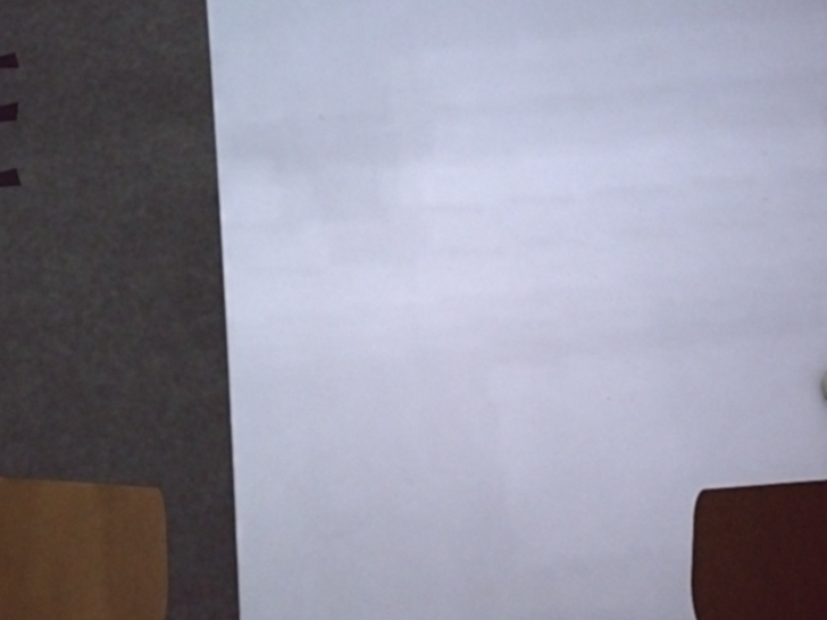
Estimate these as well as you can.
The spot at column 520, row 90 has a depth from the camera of 16.4 inches.
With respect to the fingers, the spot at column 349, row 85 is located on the left.
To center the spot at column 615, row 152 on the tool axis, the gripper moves 4.2 inches to the right and 2.1 inches up.
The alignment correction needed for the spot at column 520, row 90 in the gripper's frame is 2.4 inches to the right and 3.3 inches up.
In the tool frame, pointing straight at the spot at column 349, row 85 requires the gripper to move up.
